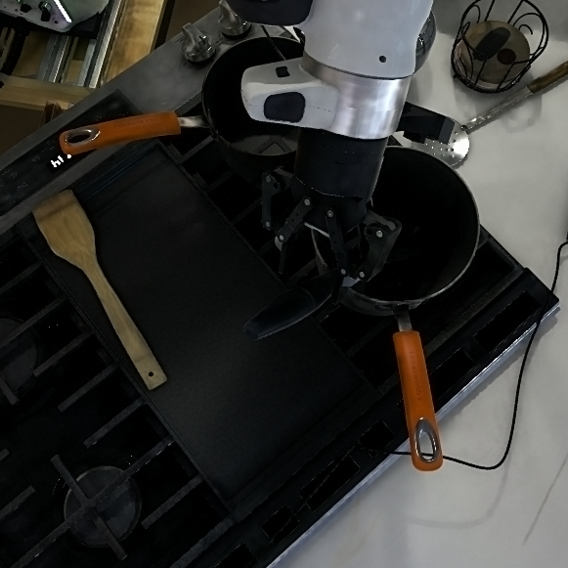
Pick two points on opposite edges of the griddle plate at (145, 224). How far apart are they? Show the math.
True span ≈ 49.3 cm
Edge pixels: (88, 172), (310, 460)
Span in pixels = √((310 − 88)² + (460 − 172)²) = 364 px
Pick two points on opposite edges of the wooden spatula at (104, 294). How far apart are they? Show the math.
True span ≈ 30.1 cm
Edge pixels: (49, 198), (157, 387)
Span in pixels = √((157 − 49)² + (387 − 198)²) = 218 px
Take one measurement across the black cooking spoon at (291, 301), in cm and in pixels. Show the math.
True span ≈ 3.1 cm
Edge pixels: (285, 291), (302, 318)
Span in pixels = √((302 − 285)² + (318 − 291)²) = 32 px
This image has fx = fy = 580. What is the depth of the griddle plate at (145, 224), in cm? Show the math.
Depth = focal length × true span / span in pixels = 580 × 49.3 / 364 = 78.6 cm
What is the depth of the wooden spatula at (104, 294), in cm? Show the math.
Depth = focal length × true span / span in pixels = 580 × 30.1 / 218 = 80.1 cm
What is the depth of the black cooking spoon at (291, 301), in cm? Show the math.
Depth = focal length × true span / span in pixels = 580 × 3.1 / 32 = 56.2 cm
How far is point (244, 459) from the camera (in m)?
0.72
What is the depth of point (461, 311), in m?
0.80
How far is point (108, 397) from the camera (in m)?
0.78
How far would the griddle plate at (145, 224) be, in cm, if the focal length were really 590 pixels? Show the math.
Depth = focal length × true span / span in pixels = 590 × 49.3 / 364 = 79.9 cm
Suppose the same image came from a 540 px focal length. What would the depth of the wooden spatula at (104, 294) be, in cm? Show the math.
Depth = focal length × true span / span in pixels = 540 × 30.1 / 218 = 74.6 cm
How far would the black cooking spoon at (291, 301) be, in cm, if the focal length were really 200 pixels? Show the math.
Depth = focal length × true span / span in pixels = 200 × 3.1 / 32 = 19.4 cm
